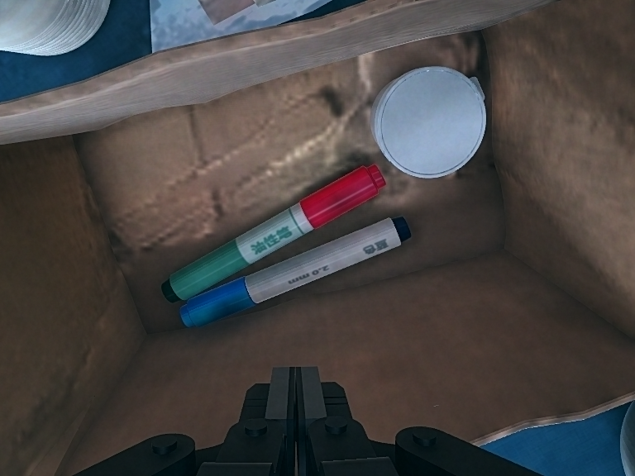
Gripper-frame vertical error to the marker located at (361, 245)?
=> Go 3.2 centimetres up.
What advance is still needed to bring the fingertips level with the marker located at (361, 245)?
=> That'd be 13.0 centimetres.
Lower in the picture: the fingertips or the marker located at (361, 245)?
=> In the picture, the fingertips appear lower than the marker located at (361, 245).
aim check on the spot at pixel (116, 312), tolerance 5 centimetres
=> Nope.
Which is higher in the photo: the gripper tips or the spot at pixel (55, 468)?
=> In the photo, the gripper tips appear higher than the spot at pixel (55, 468).
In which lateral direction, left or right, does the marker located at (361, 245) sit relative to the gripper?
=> right
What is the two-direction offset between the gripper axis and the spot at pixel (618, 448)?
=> Just 22.2 centimetres to the right and 11.5 centimetres down.
